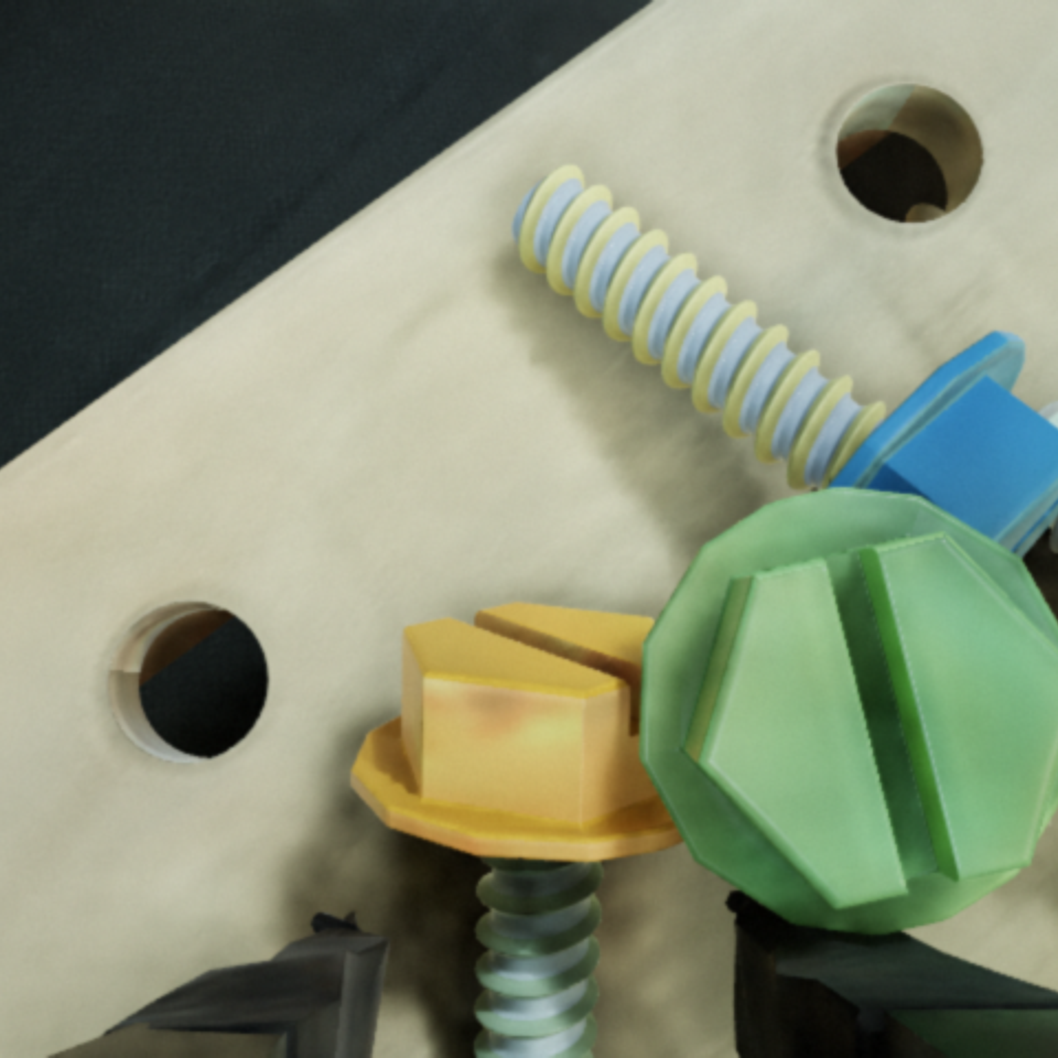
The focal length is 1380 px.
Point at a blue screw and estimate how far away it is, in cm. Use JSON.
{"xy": [783, 393], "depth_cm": 12.5}
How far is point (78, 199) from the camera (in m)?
0.281
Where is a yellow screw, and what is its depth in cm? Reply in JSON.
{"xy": [556, 741], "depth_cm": 10.9}
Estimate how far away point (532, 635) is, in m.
0.125
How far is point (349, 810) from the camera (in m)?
0.139
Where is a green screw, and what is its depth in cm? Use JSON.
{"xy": [944, 686], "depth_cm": 9.5}
